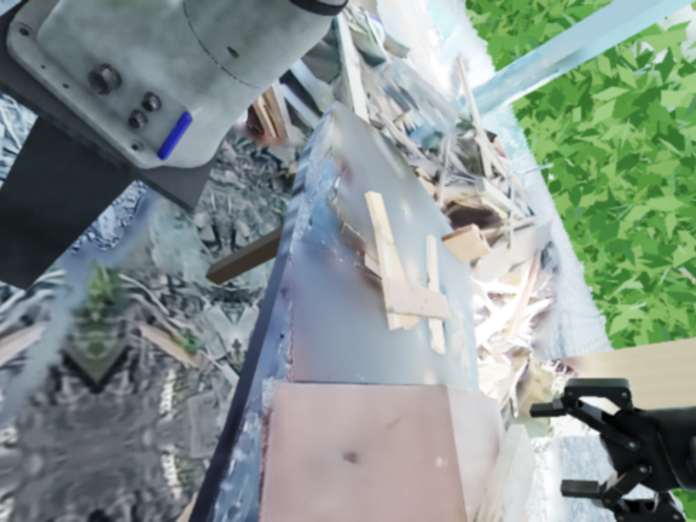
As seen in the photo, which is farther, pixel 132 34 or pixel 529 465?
pixel 529 465

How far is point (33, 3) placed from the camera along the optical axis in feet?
1.16

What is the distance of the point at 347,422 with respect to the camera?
1.390 feet

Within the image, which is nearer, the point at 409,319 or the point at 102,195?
the point at 102,195

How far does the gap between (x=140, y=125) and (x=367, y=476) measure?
0.44 metres

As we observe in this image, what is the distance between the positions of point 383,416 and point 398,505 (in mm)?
86

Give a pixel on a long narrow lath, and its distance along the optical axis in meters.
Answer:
(433,285), 0.893 meters

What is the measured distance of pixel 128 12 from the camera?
0.34 m

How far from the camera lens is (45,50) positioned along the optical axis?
1.124 feet

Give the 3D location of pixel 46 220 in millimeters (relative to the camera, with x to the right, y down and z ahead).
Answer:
(-460, -61, 547)

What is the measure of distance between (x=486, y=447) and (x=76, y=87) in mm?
613

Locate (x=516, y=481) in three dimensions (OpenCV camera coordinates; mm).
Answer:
(203, 268, 466)

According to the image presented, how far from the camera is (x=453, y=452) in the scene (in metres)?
0.41

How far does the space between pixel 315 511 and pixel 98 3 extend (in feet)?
1.76

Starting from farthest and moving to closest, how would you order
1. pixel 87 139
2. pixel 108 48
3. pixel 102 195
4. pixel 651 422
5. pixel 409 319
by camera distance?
pixel 409 319
pixel 102 195
pixel 651 422
pixel 87 139
pixel 108 48

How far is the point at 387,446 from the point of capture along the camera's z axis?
415 millimetres

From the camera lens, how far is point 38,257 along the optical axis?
0.64 metres

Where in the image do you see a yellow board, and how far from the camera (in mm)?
(394, 266), 772 mm

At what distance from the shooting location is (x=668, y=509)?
0.39 meters
